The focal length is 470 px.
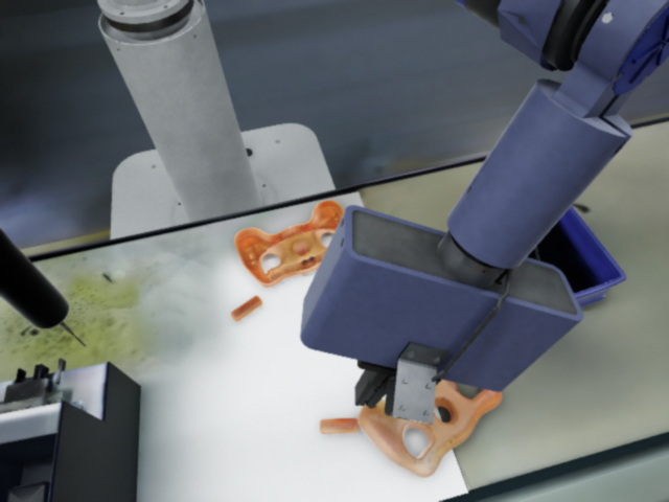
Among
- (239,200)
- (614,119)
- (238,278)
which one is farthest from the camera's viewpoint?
(239,200)

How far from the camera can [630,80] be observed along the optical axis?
189 mm

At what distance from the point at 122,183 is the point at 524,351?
114.6 centimetres

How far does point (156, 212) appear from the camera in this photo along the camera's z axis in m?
1.139

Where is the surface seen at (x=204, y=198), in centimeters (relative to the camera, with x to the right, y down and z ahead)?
(-26.9, -10.9, 96.1)

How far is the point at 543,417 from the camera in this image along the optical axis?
46.2cm

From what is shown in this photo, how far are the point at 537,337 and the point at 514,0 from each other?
0.601 feet

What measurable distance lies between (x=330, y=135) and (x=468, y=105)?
1.817ft

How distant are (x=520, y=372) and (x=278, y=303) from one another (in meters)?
0.301

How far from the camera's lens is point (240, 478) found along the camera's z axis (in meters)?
0.441

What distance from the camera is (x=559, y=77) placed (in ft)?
6.136

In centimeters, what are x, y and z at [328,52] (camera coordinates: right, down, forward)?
(-2.5, -85.4, 200.7)

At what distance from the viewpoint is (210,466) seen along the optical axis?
1.466 feet

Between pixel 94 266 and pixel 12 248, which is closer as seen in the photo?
pixel 12 248

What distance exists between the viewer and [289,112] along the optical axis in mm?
1810

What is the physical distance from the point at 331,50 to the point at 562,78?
95.6cm

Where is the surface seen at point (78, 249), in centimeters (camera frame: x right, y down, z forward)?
(-32.4, -0.2, 59.0)

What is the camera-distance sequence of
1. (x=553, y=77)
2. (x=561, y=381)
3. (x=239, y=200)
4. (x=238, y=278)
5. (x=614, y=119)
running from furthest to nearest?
(x=553, y=77)
(x=239, y=200)
(x=238, y=278)
(x=561, y=381)
(x=614, y=119)

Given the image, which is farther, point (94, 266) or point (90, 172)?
point (90, 172)

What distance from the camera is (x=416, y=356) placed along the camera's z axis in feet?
0.951

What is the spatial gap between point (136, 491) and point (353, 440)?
8.23 inches

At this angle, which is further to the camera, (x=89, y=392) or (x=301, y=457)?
(x=301, y=457)

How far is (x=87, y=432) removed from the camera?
0.366 m
